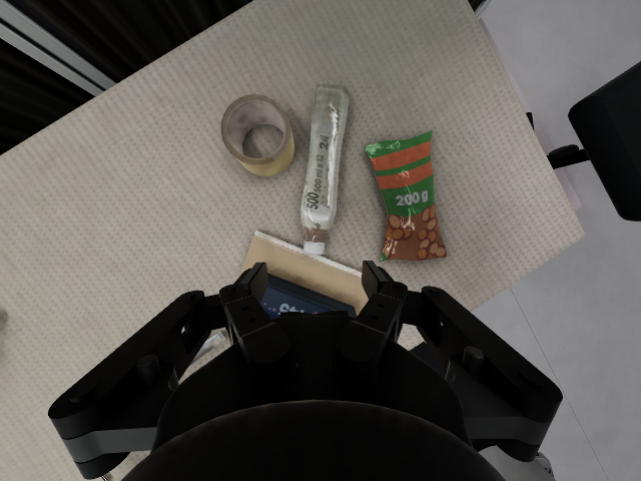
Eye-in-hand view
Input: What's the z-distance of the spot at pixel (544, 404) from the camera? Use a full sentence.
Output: The spot at pixel (544, 404) has a depth from the camera of 4.9 centimeters.
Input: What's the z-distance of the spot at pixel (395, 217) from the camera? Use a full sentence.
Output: The spot at pixel (395, 217) has a depth from the camera of 28.6 centimeters.
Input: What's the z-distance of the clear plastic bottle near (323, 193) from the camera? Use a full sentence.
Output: The clear plastic bottle near (323, 193) has a depth from the camera of 25.6 centimeters.
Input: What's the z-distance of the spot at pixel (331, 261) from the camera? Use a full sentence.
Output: The spot at pixel (331, 261) has a depth from the camera of 29.9 centimeters.
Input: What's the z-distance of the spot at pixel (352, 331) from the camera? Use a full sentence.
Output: The spot at pixel (352, 331) has a depth from the camera of 6.3 centimeters.
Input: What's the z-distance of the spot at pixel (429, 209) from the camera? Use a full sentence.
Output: The spot at pixel (429, 209) has a depth from the camera of 28.1 centimeters.
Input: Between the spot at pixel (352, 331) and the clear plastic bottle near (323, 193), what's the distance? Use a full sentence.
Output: The clear plastic bottle near (323, 193) lies at a distance from the spot at pixel (352, 331) of about 21.4 centimeters.
